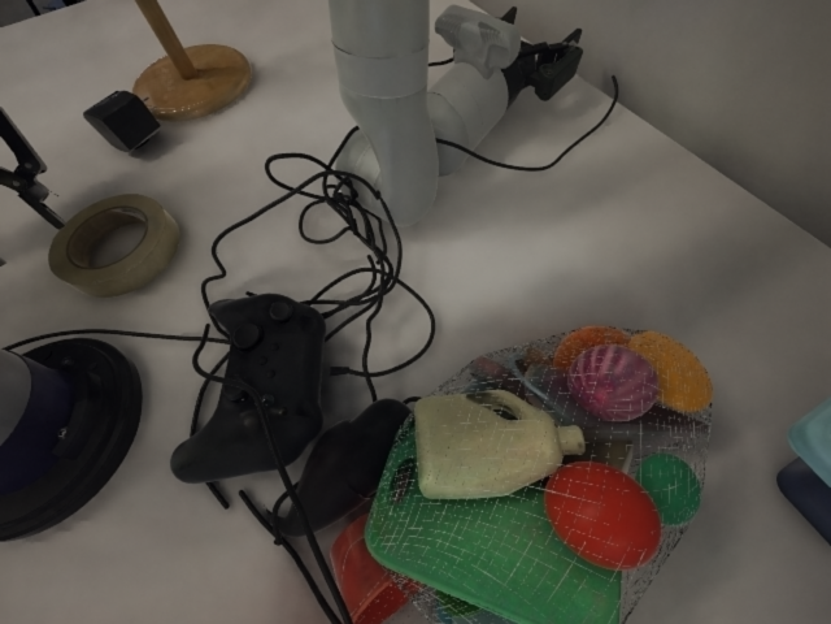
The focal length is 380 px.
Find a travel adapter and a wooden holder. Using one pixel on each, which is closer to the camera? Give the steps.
Travel adapter: at (134, 126), depth ≈ 45.0 cm
Wooden holder: at (174, 91), depth ≈ 51.1 cm
Compare the depths: 45.0 < 51.1
Closer: travel adapter
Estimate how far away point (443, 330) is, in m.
0.335
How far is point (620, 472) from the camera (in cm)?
19.0
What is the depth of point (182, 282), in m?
0.379
